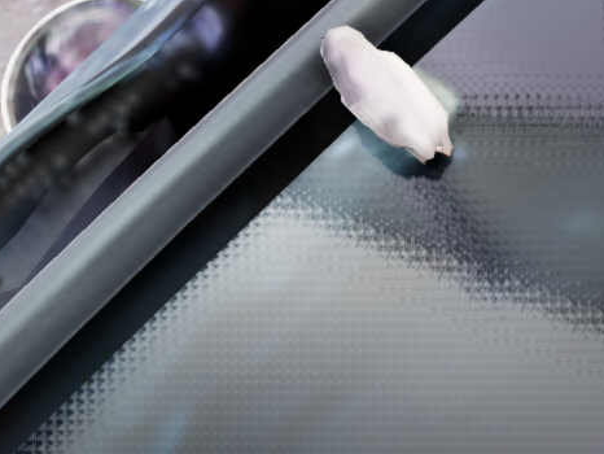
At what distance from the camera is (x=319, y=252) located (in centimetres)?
16.0

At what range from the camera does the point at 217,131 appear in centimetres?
18.0

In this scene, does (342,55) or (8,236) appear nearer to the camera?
(342,55)

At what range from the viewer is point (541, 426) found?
5.00 inches

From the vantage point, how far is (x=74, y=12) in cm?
115.2

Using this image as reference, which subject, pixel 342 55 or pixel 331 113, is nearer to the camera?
pixel 342 55

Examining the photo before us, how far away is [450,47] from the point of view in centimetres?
17.7

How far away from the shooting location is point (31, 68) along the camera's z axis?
1164 mm

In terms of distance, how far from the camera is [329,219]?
0.163 metres

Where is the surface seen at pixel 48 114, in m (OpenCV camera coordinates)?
(-0.211, -0.093, 0.643)

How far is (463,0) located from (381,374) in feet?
0.381

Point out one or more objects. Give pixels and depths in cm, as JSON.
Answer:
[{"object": "pinkish-white flake", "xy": [381, 108], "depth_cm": 16.3}]

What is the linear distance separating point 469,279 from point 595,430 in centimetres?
3.3

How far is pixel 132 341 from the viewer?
0.164 metres

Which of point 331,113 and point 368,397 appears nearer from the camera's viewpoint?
point 368,397

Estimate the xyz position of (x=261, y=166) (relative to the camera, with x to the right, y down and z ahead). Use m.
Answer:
(-0.011, -0.016, 0.202)

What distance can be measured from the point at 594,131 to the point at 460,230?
0.032 meters

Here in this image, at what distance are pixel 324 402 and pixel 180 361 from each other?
33mm
